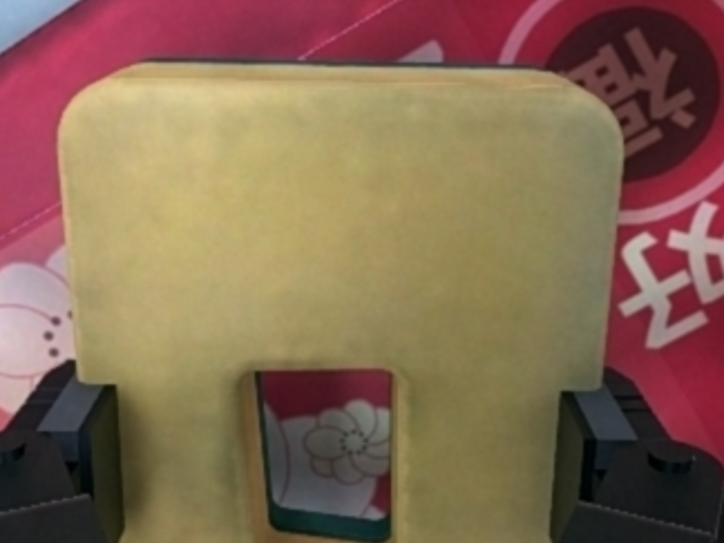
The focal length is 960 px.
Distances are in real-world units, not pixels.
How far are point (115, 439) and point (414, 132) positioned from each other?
5.7cm

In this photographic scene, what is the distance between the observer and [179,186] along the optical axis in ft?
0.398

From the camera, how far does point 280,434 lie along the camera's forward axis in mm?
202

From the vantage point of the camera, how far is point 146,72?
124 millimetres

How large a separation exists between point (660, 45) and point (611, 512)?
0.112 metres

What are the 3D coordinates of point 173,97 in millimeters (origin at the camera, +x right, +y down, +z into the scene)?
(-23, -22, 118)

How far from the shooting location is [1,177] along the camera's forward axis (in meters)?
0.191

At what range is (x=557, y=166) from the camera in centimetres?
12.1

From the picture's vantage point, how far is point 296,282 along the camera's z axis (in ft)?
0.411

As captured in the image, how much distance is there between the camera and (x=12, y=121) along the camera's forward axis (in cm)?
18.7

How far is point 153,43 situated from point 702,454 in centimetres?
12.4

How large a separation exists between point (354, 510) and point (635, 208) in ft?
0.280

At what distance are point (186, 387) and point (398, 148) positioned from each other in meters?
0.043

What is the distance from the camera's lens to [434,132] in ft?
0.392

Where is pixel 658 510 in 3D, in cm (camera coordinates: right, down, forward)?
(3.0, 2.4, 10.1)

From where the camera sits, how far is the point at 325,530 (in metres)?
0.163

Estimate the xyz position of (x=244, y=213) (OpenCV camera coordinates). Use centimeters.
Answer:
(-1.5, -0.7, 12.2)
